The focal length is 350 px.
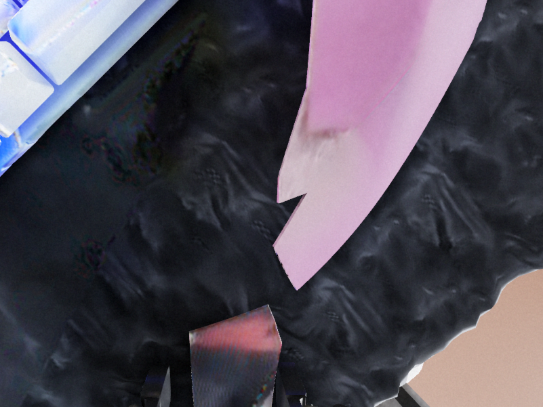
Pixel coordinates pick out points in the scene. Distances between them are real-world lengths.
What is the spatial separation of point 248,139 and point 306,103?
4.1cm

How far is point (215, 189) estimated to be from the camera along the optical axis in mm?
136

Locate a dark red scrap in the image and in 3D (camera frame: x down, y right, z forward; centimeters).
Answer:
[230,382], at (7.2, -1.7, 13.8)

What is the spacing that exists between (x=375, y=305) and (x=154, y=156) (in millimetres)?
113

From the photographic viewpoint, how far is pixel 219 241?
0.138 m

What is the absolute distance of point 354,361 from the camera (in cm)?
16.0

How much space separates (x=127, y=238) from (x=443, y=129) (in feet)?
0.445

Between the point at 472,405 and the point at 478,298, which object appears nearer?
the point at 478,298

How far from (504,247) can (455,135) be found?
5.8cm

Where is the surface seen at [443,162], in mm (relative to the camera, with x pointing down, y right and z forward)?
(-17, 71, 162)

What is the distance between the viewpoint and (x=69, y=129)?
0.119 meters

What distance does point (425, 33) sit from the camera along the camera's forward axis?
0.364ft

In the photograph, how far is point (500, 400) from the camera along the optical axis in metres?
1.250

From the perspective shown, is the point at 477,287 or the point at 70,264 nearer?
the point at 70,264

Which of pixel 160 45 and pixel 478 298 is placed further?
pixel 478 298

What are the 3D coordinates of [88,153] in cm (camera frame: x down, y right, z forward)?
(-1.8, -6.8, 12.3)

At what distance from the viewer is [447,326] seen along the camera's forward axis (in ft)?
0.555

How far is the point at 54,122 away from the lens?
0.119 m
